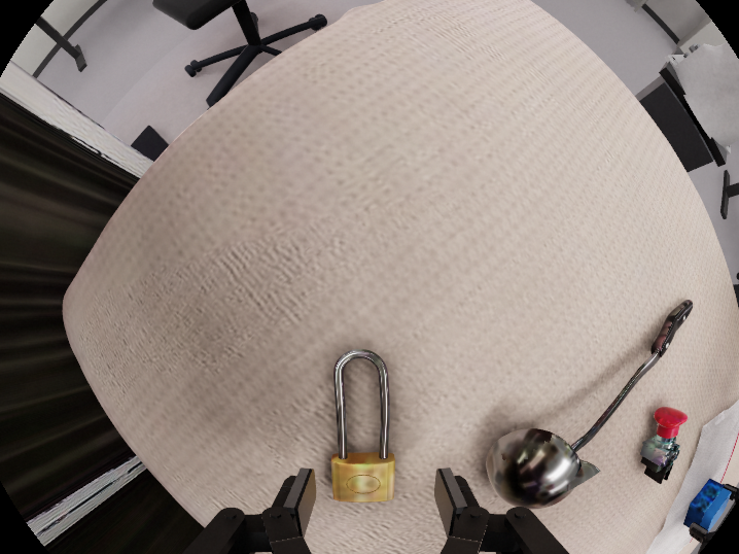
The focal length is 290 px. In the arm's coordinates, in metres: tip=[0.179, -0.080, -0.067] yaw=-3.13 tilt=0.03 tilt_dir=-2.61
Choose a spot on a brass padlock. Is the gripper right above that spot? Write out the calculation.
Brass padlock: at (378, 474)
Spot straight below the gripper: (374, 468)
Gap right in the image ≈ 0.002 m
Gap up in the image ≈ -0.005 m
Image right, in the arm's axes = (cos(yaw), sin(yaw)) = (cos(-3.13), sin(-3.13)) = (-1.000, -0.012)
Image up, in the arm's axes = (-sin(yaw), cos(yaw)) = (0.012, -1.000)
Move = gap right × image right + gap up × image up = 0.002 × (-1.000, -0.012) + (-0.005) × (0.012, -1.000) = (-0.002, 0.005) m
New position = tip + move = (0.179, -0.080) + (-0.002, 0.005) = (0.177, -0.075) m
Distance to move = √((-0.002)² + 0.005²) = 0.005 m
Lined up (within 0.02 m)? 0.005 < 0.02, so yes
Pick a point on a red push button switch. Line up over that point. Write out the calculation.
Red push button switch: at (653, 452)
Spot straight below the gripper: (374, 468)
Gap right in the image ≈ 0.259 m
Gap up in the image ≈ -0.049 m, after correcting for the viewing angle (in raw pixels, the point is above the landing spot)
Image right, in the arm's axes = (cos(yaw), sin(yaw)) = (cos(-3.13), sin(-3.13)) = (-1.000, -0.012)
Image up, in the arm's axes = (-sin(yaw), cos(yaw)) = (0.012, -1.000)
Move = gap right × image right + gap up × image up = 0.259 × (-1.000, -0.012) + (-0.049) × (0.012, -1.000) = (-0.260, 0.046) m
New position = tip + move = (0.179, -0.080) + (-0.260, 0.046) = (-0.081, -0.034) m
Distance to move = √((-0.260)² + 0.046²) = 0.264 m
Lined up already (within 0.02 m)? 0.264 ≥ 0.02, so no
